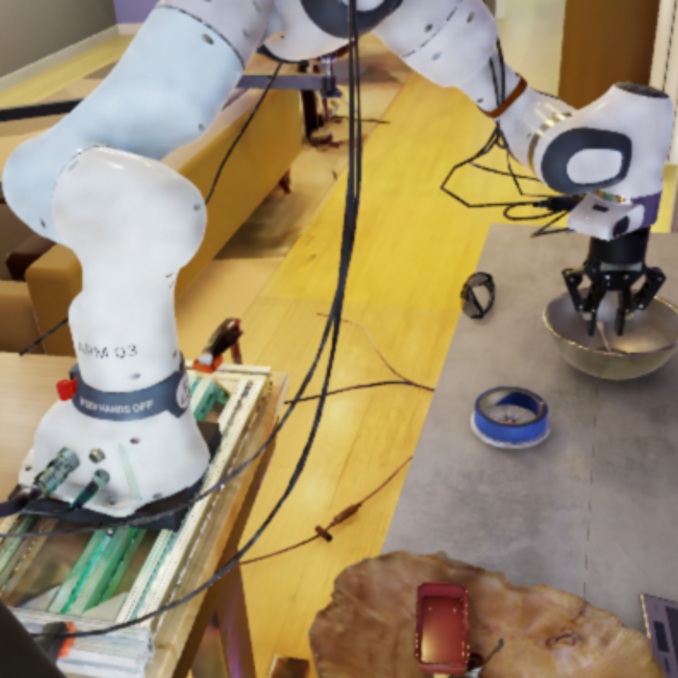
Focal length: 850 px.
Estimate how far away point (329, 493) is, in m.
2.19
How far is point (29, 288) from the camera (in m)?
2.35
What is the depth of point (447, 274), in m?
3.18
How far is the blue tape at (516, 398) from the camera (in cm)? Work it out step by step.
True span ≈ 9.5 cm
Opposite edges: (474, 415), (547, 415)
Span in pixels = 547 - 474 = 73 px
Distance = focal length · true span / span in pixels = 850 · 9.5 / 73 = 110.6 cm
